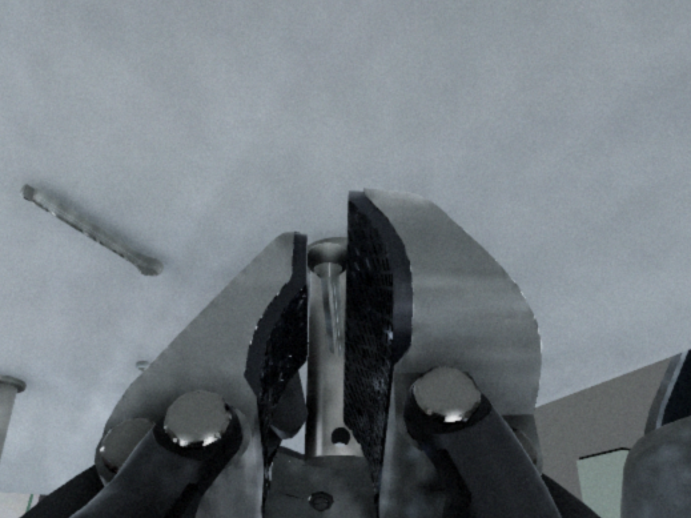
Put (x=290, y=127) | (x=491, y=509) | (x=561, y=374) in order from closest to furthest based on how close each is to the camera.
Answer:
(x=491, y=509) < (x=290, y=127) < (x=561, y=374)

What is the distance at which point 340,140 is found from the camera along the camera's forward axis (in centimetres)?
15.8

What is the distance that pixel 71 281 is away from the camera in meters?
0.230

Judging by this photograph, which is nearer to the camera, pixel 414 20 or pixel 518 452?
pixel 518 452

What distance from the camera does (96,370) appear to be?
0.320m

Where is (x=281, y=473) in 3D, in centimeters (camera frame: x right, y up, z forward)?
(-2.3, -7.8, 23.9)

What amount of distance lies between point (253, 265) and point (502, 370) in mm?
46

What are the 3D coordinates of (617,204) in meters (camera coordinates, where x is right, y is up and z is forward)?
(0.077, 0.015, 0.183)

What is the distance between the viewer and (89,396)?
0.359m

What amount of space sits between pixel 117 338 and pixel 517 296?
0.757 feet

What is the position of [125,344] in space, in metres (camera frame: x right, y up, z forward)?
(-0.095, -0.037, 0.286)

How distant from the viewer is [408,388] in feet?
0.279

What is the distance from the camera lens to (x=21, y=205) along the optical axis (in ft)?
0.610

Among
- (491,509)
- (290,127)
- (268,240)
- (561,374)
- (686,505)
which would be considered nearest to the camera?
(491,509)

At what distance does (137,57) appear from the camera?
13.5 cm

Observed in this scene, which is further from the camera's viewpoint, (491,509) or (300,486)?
(300,486)

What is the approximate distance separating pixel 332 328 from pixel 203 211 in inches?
2.37

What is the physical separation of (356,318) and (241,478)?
3.4 cm

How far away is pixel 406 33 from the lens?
128 mm

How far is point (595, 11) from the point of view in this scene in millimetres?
123

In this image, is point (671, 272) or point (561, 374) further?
point (561, 374)

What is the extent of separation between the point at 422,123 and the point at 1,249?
14.2 cm

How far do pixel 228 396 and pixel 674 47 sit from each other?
11.0 centimetres
